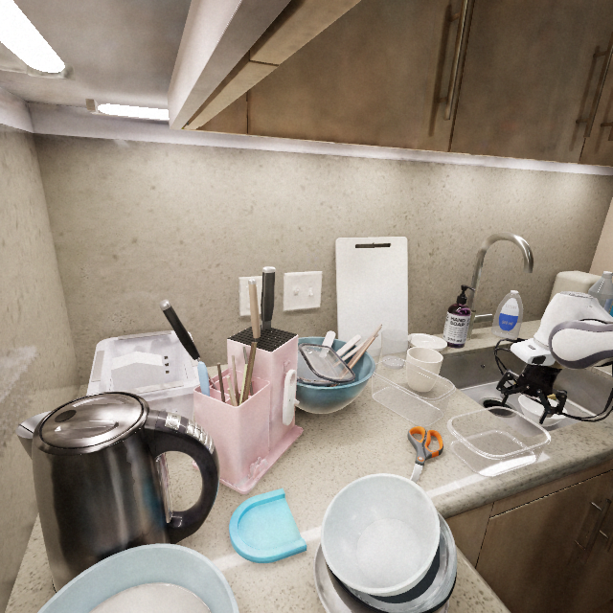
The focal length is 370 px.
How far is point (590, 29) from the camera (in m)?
0.796
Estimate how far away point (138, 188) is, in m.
0.847
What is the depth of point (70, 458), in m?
0.394
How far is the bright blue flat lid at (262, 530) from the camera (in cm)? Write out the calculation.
Actual size ≈ 10.5 cm
Opposite edges: (230, 543), (293, 518)
Size in pixels = √((293 − 230)² + (543 − 518)²) = 68 px
Depth = focal length × actual size / size in pixels = 370 × 10.5 / 68 = 57.1 cm
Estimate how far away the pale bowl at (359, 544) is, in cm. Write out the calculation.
Actual size ≈ 14.8 cm
Opposite edges: (361, 590), (399, 476)
Size in pixels = √((399 − 361)² + (590 − 476)²) = 120 px
Depth = focal length × actual size / size in pixels = 370 × 14.8 / 120 = 45.6 cm
